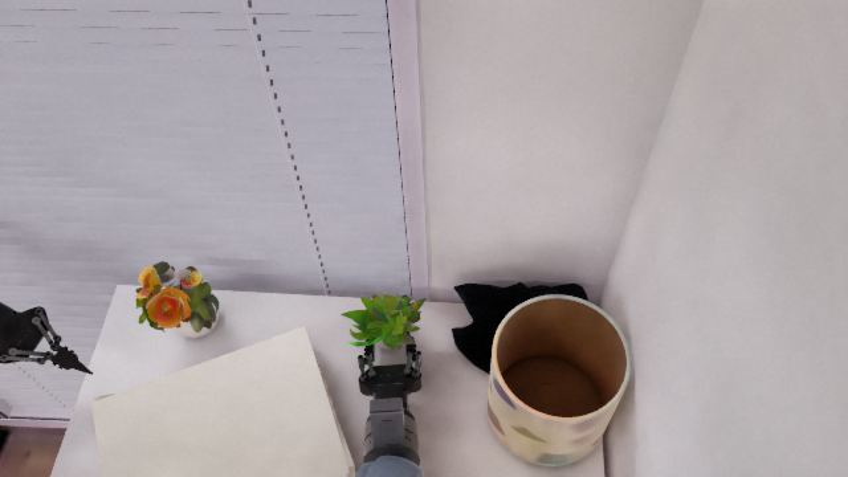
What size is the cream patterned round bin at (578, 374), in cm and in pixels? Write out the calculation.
True span ≈ 24.8 cm
Edge pixels: (514, 453), (589, 302)
Apparent span = √((589 − 514)² + (453 − 302)²) = 169 px
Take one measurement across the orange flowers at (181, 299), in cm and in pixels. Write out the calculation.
True span ≈ 14.0 cm
Edge pixels: (135, 290), (218, 307)
Apparent span = √((218 − 135)² + (307 − 290)²) = 85 px
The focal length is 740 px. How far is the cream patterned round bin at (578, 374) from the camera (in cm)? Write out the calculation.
Distance from the camera = focal length × true span ÷ apparent span = 740 × 24.8 ÷ 169 = 108.6 cm
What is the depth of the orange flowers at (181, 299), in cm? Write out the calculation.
Distance from the camera = focal length × true span ÷ apparent span = 740 × 14.0 ÷ 85 = 121.9 cm
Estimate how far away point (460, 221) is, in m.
1.06
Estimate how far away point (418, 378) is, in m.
1.08
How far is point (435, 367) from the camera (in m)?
1.17
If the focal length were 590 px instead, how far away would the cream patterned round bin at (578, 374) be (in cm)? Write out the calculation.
Distance from the camera = focal length × true span ÷ apparent span = 590 × 24.8 ÷ 169 = 86.6 cm
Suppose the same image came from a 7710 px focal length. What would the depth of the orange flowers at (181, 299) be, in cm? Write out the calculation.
Distance from the camera = focal length × true span ÷ apparent span = 7710 × 14.0 ÷ 85 = 1269.9 cm
